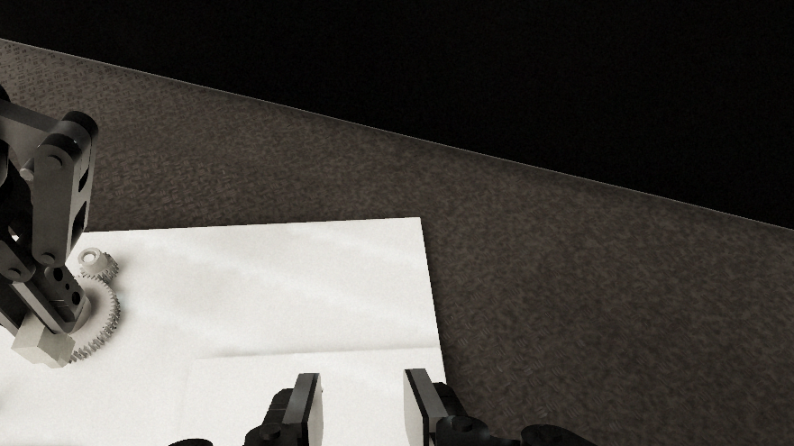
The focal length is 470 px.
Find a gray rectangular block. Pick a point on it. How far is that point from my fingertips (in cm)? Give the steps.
Where the fingertips would meet: at (363, 407), depth ≈ 14.9 cm
Gray rectangular block: at (55, 349), depth ≈ 22.2 cm
Forward = object depth − fingertip depth = 22.2 − 14.9 = 7.3 cm
Right of the fingertips ≈ -14.4 cm
Down from the fingertips ≈ -0.8 cm
Distance = √(forward² + right² + down²) = √(7.3² + (-14.4)² + (-0.8)²) = 16.2 cm
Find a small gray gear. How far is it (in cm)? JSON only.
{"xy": [104, 272], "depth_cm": 31.9}
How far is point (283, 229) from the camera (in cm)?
34.8
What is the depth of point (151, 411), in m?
0.277
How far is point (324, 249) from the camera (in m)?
0.338
